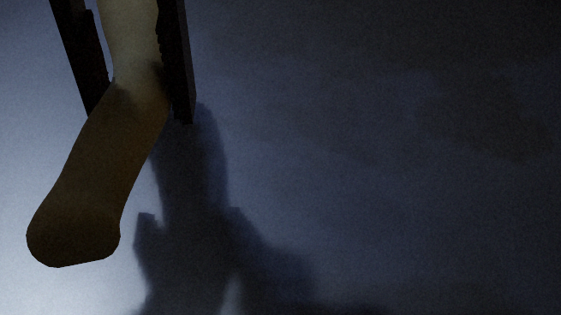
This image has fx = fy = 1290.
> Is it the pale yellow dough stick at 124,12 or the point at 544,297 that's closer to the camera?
the point at 544,297
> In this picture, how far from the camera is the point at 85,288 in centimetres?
48.8 cm
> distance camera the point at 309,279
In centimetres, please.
48.0 cm
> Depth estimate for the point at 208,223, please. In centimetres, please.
51.3 cm
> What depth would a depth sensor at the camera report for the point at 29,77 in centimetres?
61.7 cm
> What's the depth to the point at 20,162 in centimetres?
56.0 cm
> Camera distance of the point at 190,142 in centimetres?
56.0 cm
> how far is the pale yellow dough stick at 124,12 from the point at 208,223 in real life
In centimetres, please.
10.0 cm
